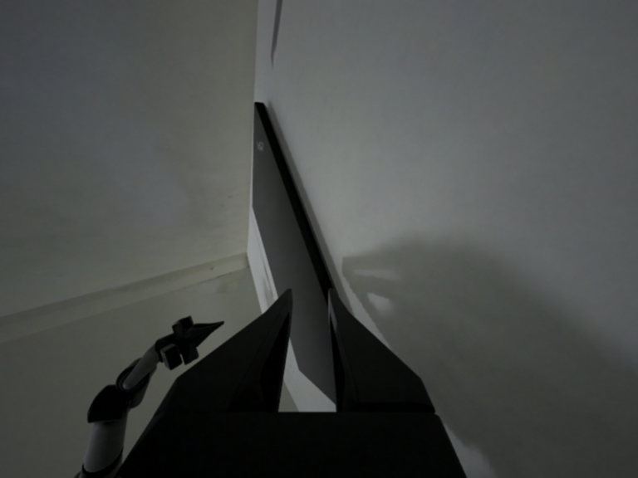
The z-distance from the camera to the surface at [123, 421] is 42.4 cm.
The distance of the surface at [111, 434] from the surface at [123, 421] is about 2.3 cm.
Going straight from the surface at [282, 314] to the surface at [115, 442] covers 69.5 cm.
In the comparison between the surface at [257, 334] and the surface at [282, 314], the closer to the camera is the surface at [257, 334].
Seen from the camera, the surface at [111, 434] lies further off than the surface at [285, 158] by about 22.4 cm.
